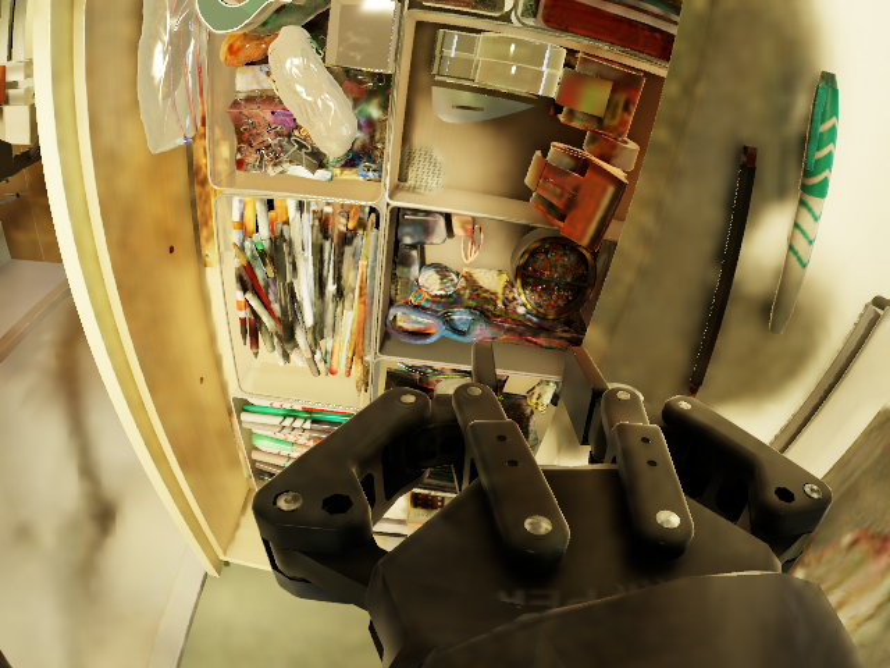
- hand lateral shift for the surface at (x=757, y=298): 6 in right
- fingertips to the surface at (x=490, y=228): 10 in
- pre-approach TCP alignment for the surface at (x=683, y=61): 3 in right; 5 in up
